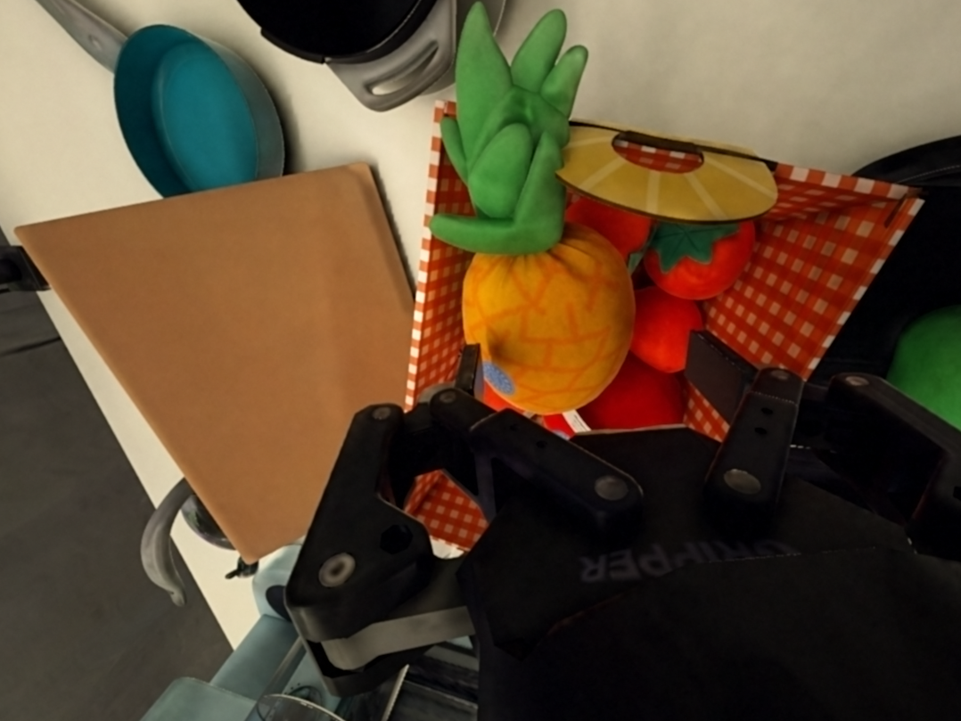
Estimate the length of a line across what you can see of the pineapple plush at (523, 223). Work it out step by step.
True span ~ 15.7 cm
Edges: (482, 4), (560, 413)
Span in pixels = sqrt((560 - 482)**2 + (413 - 4)**2) = 416 px
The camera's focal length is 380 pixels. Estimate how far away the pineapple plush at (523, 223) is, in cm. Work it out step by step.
Depth = focal length * true span / span in pixels = 380 * 15.7 / 416 = 14.3 cm
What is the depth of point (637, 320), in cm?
22.5
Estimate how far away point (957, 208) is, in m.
0.207
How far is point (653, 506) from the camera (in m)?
0.076
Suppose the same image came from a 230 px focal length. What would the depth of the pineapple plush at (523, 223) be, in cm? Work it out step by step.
Depth = focal length * true span / span in pixels = 230 * 15.7 / 416 = 8.7 cm
